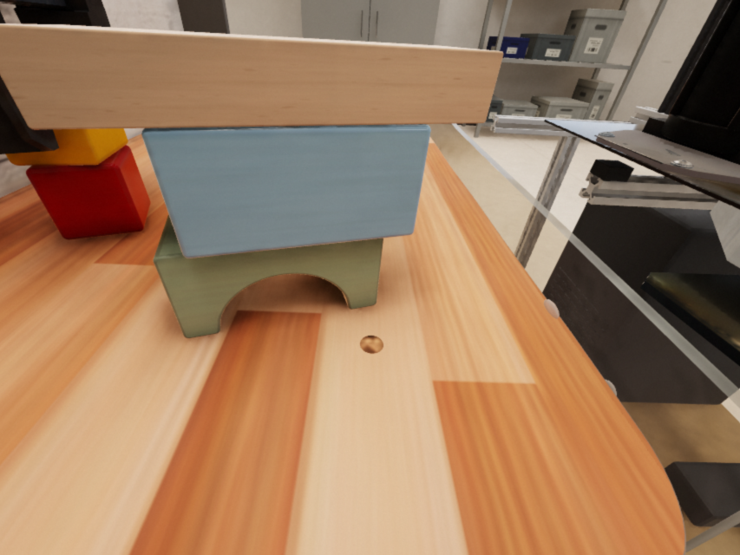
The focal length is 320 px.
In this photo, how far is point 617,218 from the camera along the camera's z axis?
0.425m

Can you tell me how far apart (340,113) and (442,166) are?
18.7cm

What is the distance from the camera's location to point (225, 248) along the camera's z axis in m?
0.077

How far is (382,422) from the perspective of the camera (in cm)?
7.8

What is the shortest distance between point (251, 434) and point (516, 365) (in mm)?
74

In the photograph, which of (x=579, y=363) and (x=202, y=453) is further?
(x=579, y=363)

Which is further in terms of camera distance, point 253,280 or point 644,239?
point 644,239

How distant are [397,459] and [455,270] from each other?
7.9cm

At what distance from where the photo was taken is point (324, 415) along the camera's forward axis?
79mm

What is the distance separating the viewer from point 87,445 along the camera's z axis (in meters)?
0.069

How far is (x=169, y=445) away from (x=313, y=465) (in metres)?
0.032

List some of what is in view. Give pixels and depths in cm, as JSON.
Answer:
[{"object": "natural wood rectangular block", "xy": [165, 89], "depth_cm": 5.6}, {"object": "red block", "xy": [122, 189], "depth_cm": 12.8}, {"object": "blue rectangular block", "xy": [324, 184], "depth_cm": 7.5}]

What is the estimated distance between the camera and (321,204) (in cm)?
7.8

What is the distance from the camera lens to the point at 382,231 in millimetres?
88

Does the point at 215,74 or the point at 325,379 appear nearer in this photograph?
the point at 215,74

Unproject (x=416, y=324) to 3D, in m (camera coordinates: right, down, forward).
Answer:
(0.015, 0.015, 0.106)

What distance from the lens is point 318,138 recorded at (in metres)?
0.069

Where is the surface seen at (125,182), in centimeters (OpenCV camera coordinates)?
(-9.9, -3.8, 12.8)
